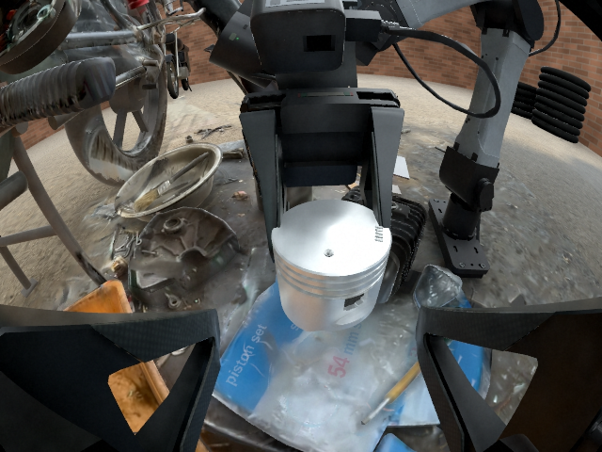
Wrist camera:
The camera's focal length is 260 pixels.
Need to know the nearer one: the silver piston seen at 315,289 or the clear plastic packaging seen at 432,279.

silver piston

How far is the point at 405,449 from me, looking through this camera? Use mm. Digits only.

164

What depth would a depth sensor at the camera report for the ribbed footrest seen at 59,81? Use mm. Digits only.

78

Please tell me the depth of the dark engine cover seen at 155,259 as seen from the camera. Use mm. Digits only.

357

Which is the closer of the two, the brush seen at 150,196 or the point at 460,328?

point at 460,328

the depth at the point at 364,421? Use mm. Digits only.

184

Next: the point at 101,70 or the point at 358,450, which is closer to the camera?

point at 101,70

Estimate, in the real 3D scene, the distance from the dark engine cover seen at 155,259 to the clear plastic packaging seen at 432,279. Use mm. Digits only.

406

